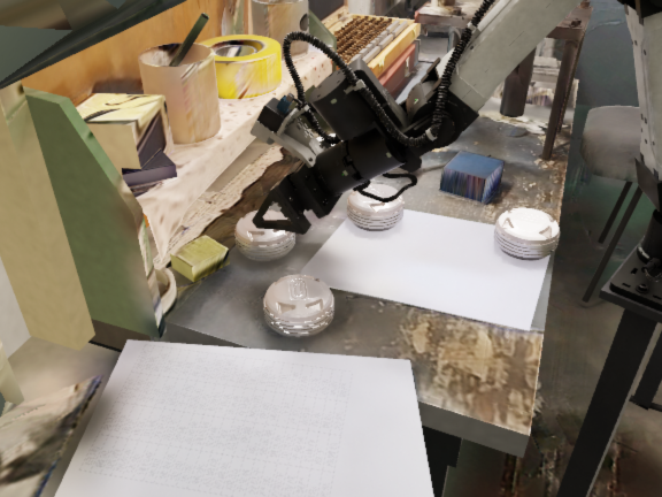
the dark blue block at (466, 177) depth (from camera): 37.7 inches
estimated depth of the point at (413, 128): 26.5 inches
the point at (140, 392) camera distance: 25.7 inches
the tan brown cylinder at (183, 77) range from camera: 28.0 inches
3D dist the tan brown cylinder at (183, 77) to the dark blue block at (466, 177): 18.0 inches
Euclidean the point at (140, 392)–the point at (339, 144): 14.2 inches
